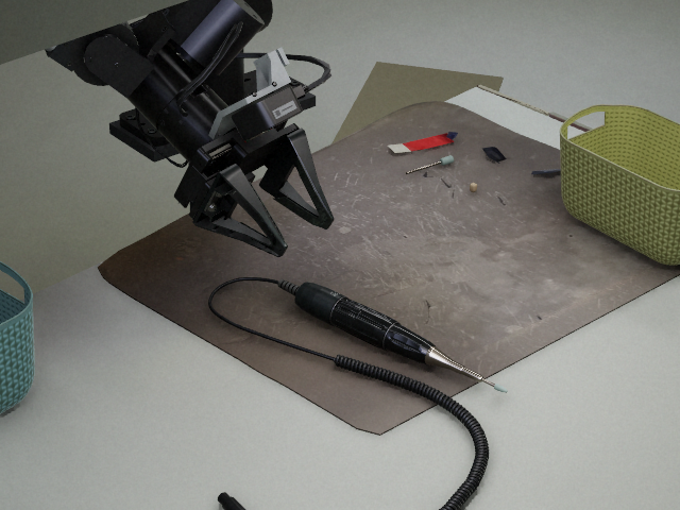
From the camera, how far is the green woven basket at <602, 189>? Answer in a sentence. The camera is 1.33 m from the green woven basket at <602, 189>.
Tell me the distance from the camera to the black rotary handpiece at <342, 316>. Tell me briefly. 1.21 m or so.
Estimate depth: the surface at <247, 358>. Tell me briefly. About 1.19 m from the camera.
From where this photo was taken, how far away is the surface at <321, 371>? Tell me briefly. 1.18 m.
